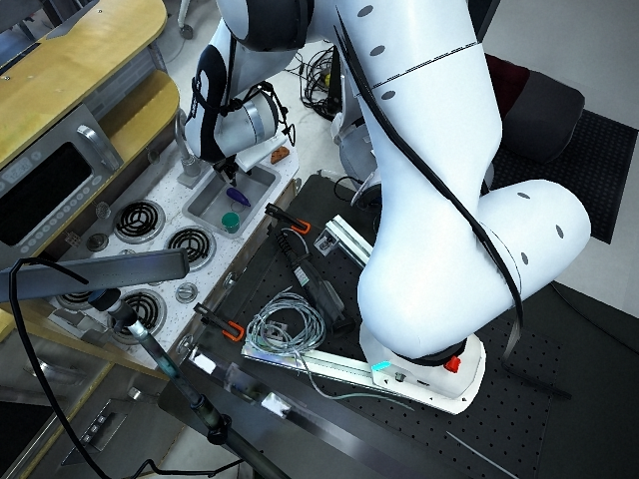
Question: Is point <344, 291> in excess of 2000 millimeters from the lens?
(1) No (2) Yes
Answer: 1

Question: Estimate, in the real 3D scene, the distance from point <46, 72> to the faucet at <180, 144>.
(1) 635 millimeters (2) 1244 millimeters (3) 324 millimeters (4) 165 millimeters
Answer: 3

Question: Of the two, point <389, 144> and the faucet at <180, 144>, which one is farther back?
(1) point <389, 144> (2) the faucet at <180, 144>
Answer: 2

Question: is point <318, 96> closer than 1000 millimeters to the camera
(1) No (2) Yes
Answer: 1

